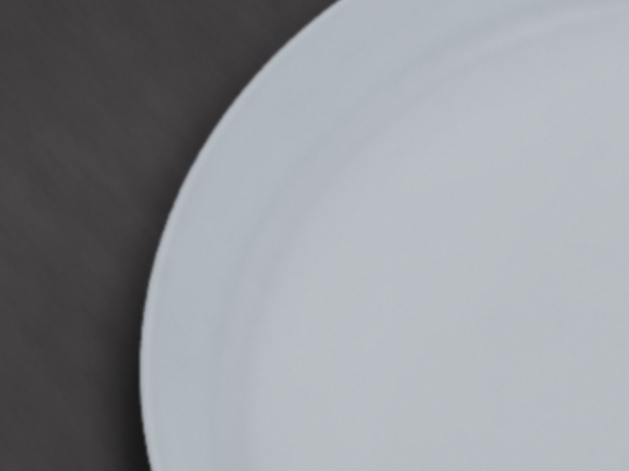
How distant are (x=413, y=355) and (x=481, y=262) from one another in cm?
2.2

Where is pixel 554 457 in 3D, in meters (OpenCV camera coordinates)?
(0.040, 0.037, 0.475)

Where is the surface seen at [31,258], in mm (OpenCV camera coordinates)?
(-51, 4, 511)

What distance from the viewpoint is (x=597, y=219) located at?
1.644ft

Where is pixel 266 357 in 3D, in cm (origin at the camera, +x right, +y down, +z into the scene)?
(-0.8, 2.1, 49.0)

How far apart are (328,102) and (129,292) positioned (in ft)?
0.162

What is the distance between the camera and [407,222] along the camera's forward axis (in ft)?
1.653

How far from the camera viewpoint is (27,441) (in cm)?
49.0

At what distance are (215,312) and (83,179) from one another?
0.046 metres

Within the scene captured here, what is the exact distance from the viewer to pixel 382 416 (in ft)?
1.582

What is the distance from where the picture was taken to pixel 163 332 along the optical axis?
475 mm

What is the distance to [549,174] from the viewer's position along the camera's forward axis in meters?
0.507

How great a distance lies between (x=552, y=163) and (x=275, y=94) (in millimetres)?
52

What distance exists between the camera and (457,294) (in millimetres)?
495

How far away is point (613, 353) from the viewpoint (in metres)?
0.485

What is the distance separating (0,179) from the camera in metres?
0.521
